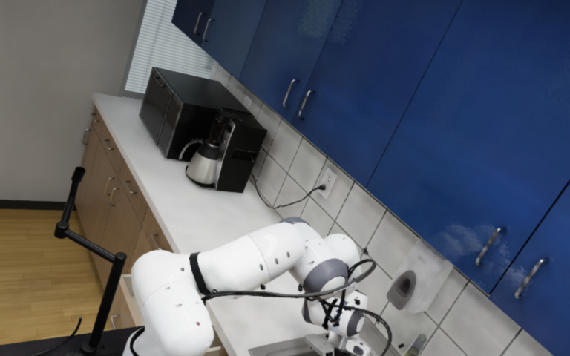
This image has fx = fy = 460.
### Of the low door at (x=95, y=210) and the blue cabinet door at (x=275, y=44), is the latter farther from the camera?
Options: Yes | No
No

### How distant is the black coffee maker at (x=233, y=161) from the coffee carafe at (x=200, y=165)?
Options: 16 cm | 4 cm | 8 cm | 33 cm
16 cm

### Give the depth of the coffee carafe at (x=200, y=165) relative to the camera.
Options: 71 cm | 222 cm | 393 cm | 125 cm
222 cm

